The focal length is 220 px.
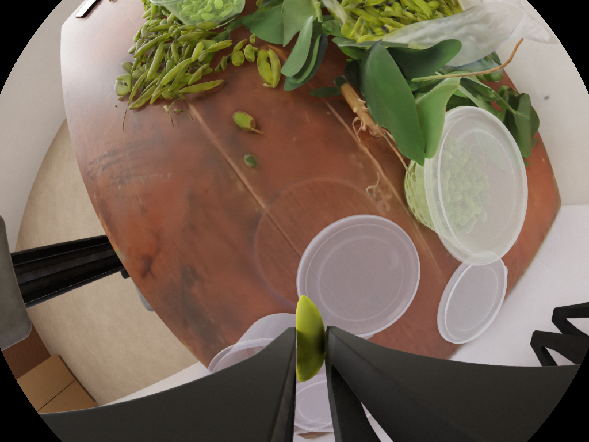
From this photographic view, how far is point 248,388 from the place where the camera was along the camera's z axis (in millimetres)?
22

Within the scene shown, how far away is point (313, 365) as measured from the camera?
64 mm

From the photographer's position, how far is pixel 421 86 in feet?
0.52

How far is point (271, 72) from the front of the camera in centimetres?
17.6

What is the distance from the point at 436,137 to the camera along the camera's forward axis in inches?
3.62

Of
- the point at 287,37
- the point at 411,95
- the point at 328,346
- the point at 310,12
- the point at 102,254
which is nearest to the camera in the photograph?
the point at 328,346

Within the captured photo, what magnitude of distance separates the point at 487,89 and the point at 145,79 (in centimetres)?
39.1

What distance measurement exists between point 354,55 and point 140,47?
0.25 m

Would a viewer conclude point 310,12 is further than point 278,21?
No

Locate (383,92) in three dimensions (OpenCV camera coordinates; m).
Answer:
(0.058, -0.083, 0.119)

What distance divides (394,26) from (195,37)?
0.670 ft

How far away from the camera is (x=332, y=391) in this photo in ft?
0.16

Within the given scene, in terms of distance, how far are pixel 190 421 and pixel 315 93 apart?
0.700 ft

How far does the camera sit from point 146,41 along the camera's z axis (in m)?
0.15

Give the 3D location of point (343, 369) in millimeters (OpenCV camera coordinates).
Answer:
(11, 35, 43)

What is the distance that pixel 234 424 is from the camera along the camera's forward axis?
0.044 feet

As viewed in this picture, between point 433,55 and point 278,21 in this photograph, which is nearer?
point 433,55
